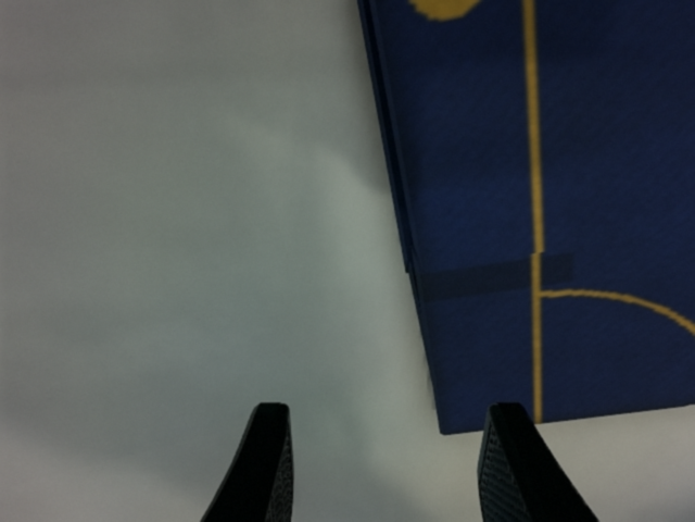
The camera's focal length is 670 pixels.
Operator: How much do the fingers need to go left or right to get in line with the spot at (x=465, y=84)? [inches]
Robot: Right 0.7 inches
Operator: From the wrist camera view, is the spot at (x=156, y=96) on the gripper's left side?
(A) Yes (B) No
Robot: A
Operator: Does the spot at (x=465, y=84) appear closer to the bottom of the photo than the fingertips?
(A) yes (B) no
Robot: B
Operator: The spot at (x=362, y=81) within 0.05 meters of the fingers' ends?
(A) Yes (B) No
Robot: B
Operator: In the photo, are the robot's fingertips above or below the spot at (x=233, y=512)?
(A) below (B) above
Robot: B
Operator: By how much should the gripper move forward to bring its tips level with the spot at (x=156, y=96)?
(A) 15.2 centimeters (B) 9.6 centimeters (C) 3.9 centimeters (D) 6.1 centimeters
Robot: D
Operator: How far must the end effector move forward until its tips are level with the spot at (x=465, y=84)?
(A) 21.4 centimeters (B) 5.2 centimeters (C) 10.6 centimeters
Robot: B
